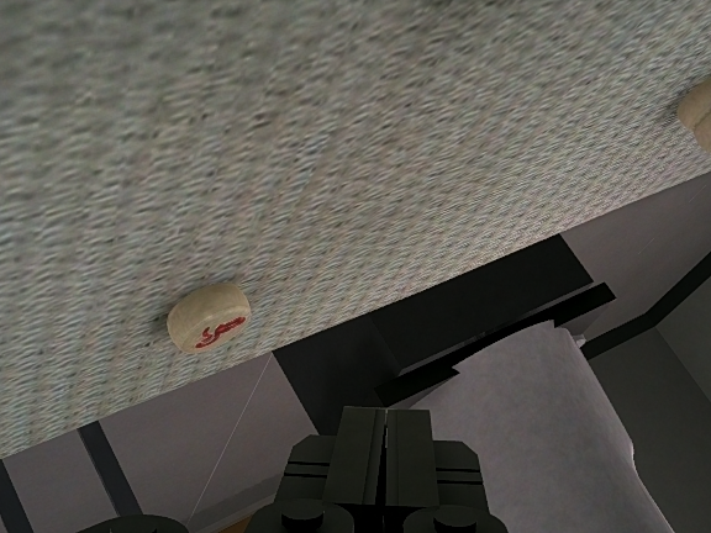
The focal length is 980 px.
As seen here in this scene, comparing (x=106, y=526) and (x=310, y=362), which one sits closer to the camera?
(x=106, y=526)

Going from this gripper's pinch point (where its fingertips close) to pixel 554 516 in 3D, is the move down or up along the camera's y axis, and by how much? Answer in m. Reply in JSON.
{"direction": "down", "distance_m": 0.097}

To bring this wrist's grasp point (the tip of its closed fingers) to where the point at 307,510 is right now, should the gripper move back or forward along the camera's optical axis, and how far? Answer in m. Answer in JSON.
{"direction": "back", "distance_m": 0.039}

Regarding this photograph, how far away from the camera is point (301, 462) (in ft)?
0.466

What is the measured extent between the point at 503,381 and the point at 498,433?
28mm

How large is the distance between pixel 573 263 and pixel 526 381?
8.6 cm

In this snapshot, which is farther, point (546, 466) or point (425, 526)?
point (546, 466)

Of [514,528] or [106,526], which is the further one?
[514,528]

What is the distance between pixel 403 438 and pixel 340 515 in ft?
0.090

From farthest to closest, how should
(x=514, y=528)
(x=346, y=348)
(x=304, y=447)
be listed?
(x=346, y=348) → (x=514, y=528) → (x=304, y=447)

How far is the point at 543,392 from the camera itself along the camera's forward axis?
1.755ft

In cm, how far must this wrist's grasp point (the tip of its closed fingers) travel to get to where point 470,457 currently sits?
1.5

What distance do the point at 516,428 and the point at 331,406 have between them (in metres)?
0.126

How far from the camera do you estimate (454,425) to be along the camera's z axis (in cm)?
53.0

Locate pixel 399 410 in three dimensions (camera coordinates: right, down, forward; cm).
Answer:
(0.7, 2.2, 15.2)

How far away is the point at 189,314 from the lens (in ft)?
0.942

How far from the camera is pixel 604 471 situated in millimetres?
528

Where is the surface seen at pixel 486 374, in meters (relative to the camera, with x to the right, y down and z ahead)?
(0.071, 0.058, 0.530)

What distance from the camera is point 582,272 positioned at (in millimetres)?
576

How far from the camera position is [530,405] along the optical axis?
530 mm

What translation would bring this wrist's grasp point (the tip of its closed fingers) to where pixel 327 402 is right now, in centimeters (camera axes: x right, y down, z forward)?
(-2.1, 5.0, 45.2)

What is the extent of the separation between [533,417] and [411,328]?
0.082 metres

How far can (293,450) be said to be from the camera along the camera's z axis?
0.478 ft

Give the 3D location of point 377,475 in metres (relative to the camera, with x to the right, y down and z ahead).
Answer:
(0.003, 0.027, 0.129)

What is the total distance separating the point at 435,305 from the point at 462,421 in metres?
0.064

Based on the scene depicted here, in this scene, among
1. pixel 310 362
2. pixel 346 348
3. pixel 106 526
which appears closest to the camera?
pixel 106 526

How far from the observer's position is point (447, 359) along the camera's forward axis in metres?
0.532
